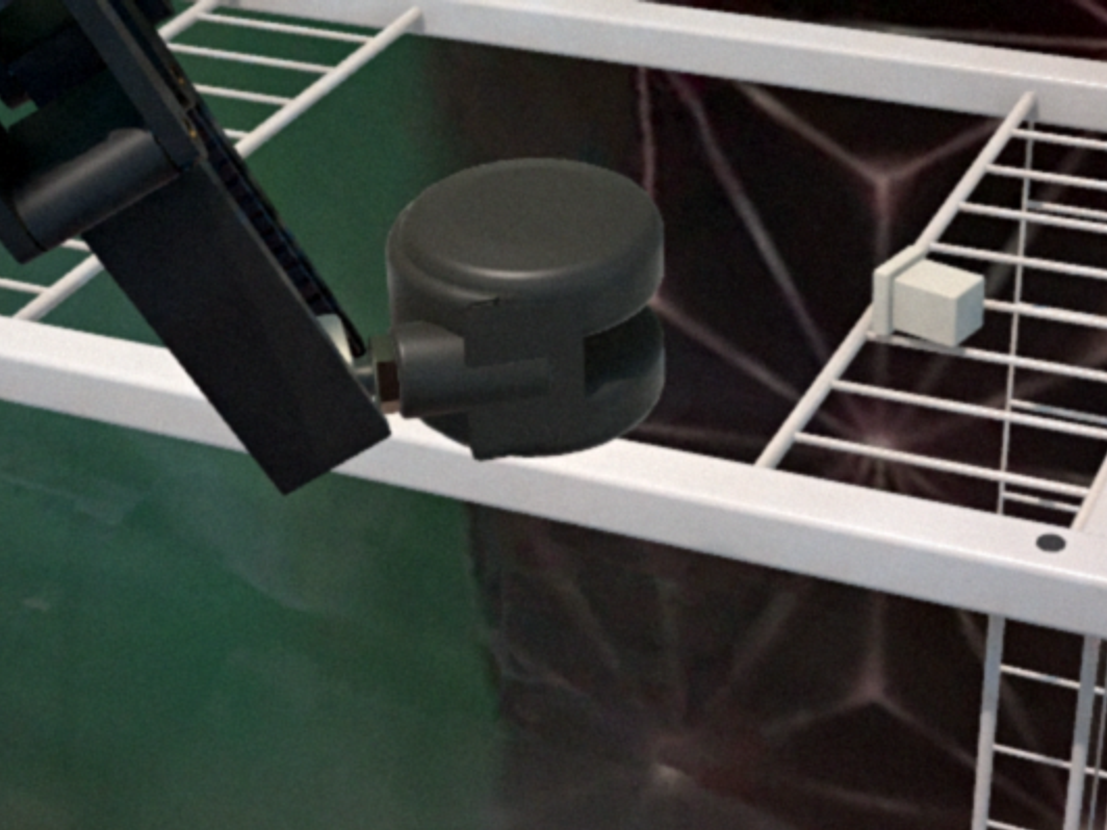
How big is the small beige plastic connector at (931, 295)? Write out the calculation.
Real span ≈ 2.9 cm
Opposite edges: (874, 287), (984, 304)
Span in pixels = sqrt((984 - 874)^2 + (304 - 287)^2) = 111 px
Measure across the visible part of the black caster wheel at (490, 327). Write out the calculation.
Real span ≈ 5.8 cm
Opposite edges: (490, 164), (490, 459)
Span in pixels = 459 - 164 = 295 px
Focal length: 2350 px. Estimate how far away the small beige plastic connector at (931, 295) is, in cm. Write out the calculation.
Distance from the camera = focal length * real span / span in pixels = 2350 * 2.9 / 111 = 61.4 cm
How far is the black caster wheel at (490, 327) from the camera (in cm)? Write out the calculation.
Distance from the camera = focal length * real span / span in pixels = 2350 * 5.8 / 295 = 46.2 cm
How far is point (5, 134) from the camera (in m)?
0.374
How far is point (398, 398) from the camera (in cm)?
42.6
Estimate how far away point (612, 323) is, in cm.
42.9
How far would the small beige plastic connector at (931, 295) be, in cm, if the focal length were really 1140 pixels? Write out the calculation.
Distance from the camera = focal length * real span / span in pixels = 1140 * 2.9 / 111 = 29.8 cm
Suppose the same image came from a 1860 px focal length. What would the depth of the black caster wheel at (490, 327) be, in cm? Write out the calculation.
Distance from the camera = focal length * real span / span in pixels = 1860 * 5.8 / 295 = 36.6 cm
